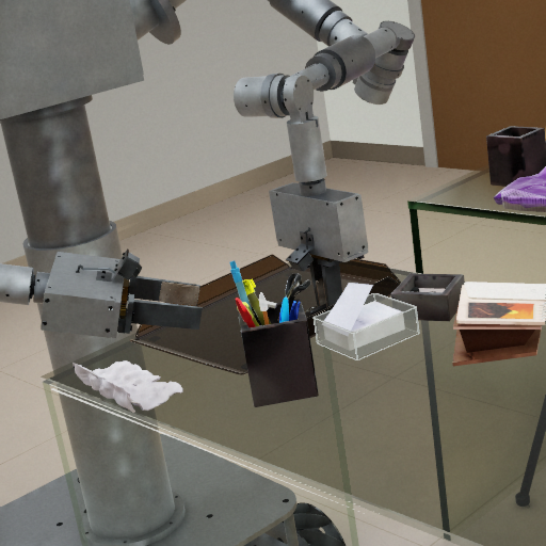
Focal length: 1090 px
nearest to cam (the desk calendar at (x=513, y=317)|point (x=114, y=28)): the desk calendar at (x=513, y=317)
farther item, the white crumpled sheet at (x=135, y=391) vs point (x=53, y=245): point (x=53, y=245)
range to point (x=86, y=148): 1.74 m
